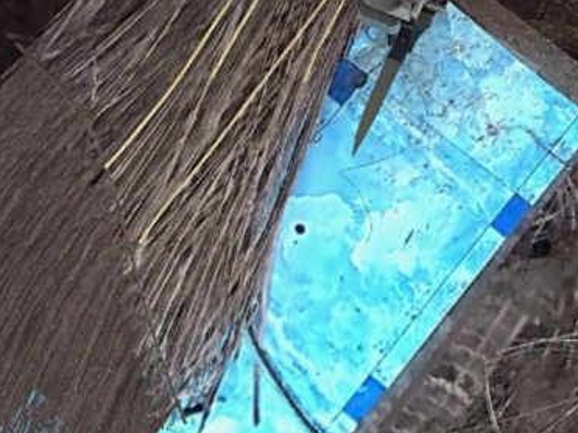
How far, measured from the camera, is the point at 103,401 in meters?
1.064

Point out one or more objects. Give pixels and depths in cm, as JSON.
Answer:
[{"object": "knife", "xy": [391, 69], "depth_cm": 110.2}]

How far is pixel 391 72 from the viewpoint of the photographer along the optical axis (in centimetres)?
110.1

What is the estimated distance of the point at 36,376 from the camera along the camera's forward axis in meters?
1.071

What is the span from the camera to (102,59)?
1.118 metres

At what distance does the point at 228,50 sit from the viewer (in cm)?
110.6

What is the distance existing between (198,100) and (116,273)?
0.210 metres

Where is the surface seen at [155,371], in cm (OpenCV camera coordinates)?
(-14.2, 16.7, 106.3)

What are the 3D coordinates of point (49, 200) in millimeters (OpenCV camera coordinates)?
(-260, -18, 1099)

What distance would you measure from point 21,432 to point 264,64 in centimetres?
47.7

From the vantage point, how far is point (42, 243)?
1101mm

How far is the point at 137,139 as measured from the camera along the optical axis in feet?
3.574

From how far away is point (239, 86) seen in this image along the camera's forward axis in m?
1.112

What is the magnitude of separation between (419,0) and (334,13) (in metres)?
0.243

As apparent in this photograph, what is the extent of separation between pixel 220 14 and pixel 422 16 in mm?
248
